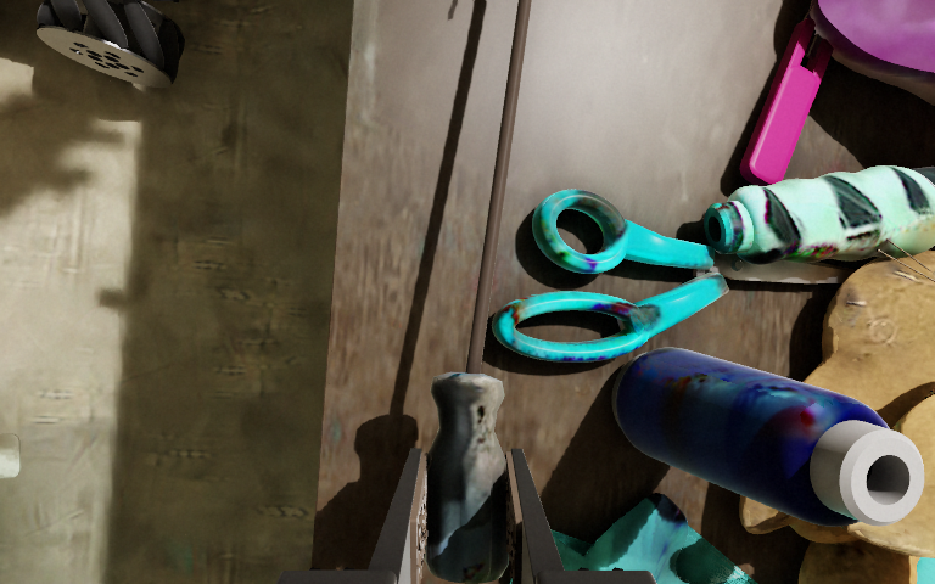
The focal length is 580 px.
### Give the true size of the navy blue thread spool near <733, 424> along its longest axis. Answer in inches. No need to be exact. Use a full sentence.
The estimated length of the navy blue thread spool near <733, 424> is 5 inches.

### Determine whether the navy blue thread spool near <733, 424> is narrower than 0.73 inches.
no

### Which would the camera see as farther away: the navy blue thread spool near <733, 424> or the teal handled scissors? Use a full sentence.
Of the navy blue thread spool near <733, 424> and the teal handled scissors, the one with the larger depth is the teal handled scissors.

